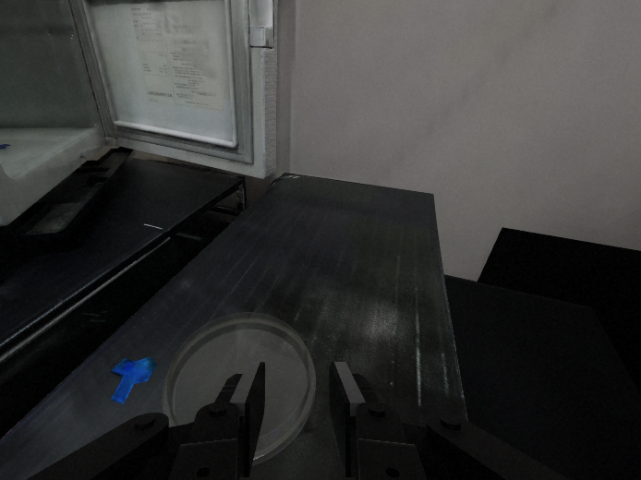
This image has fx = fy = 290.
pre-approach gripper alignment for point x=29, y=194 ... 283 mm to the left / 117 mm up
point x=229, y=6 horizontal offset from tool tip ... 76 mm to the left
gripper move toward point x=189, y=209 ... 148 mm to the left / 115 mm up / 277 mm forward
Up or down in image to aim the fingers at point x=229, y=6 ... Up
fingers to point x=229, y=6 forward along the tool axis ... 189 mm
